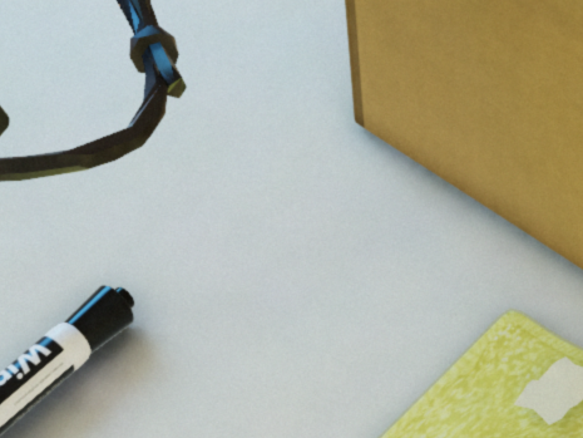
- Camera distance of the dry-erase marker @ [1, 393]?
- ~71.2 centimetres
- depth of the spot at pixel [380, 426]
- ~71.3 centimetres
- Could you tell me how far apart the spot at pixel [114, 122] and the spot at pixel [380, 426] really are?
- ~20.8 centimetres
